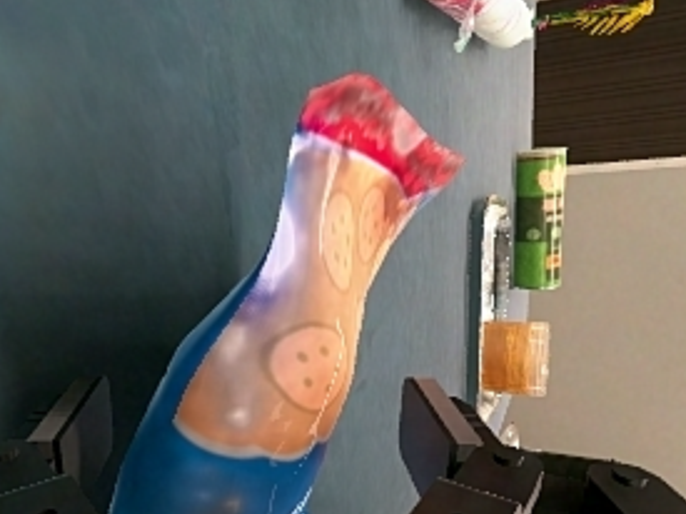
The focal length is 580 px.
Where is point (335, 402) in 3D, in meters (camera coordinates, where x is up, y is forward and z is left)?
(-0.037, 0.142, 0.003)

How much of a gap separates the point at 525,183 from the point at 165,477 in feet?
2.860

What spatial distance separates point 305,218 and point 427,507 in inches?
2.39

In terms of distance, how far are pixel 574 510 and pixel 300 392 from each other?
0.183ft

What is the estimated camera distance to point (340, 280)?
138mm

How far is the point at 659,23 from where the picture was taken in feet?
4.894

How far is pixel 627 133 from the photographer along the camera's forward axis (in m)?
1.679

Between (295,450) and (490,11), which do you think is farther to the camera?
(490,11)

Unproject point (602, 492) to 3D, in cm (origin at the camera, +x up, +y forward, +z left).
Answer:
(-4.0, 10.0, -4.2)

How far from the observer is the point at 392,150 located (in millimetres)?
159

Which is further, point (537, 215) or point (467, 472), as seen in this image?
point (537, 215)

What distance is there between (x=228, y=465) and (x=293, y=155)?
0.064 meters

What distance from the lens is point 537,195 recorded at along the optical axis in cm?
91.6

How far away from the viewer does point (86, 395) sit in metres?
0.123

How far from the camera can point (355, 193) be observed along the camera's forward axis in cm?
14.4

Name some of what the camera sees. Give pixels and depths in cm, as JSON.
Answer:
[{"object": "yellow feather ornament", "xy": [584, 13], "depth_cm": 85.9}, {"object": "rectangular metal tray", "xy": [492, 253], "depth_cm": 77.3}]

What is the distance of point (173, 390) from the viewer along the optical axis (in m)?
0.113

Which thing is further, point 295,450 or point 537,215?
point 537,215
